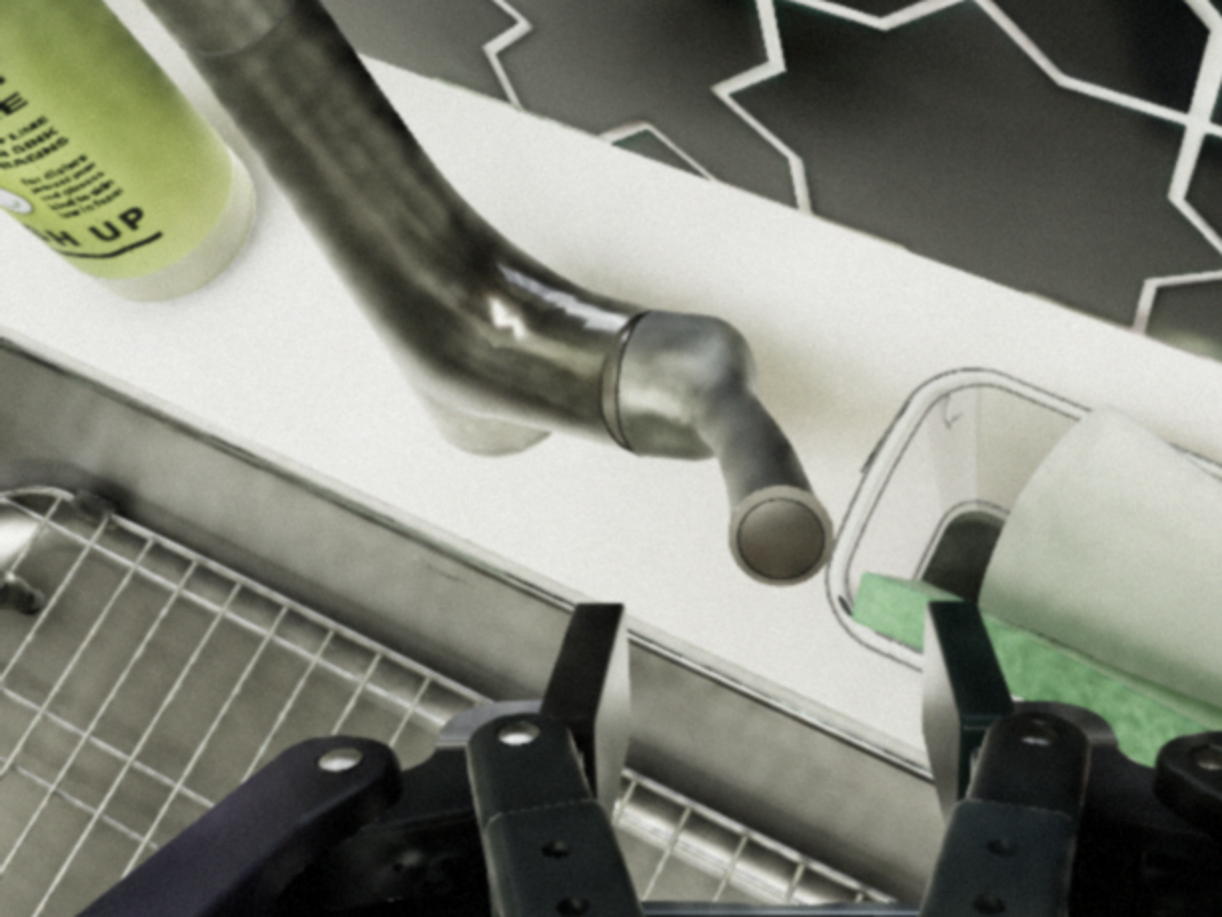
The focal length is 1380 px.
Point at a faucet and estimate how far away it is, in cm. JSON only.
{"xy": [452, 276], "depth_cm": 33.4}
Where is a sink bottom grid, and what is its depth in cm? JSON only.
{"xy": [10, 596], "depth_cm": 66.7}
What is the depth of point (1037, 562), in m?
0.35
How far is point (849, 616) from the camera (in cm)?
31.8
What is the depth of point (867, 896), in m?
0.57
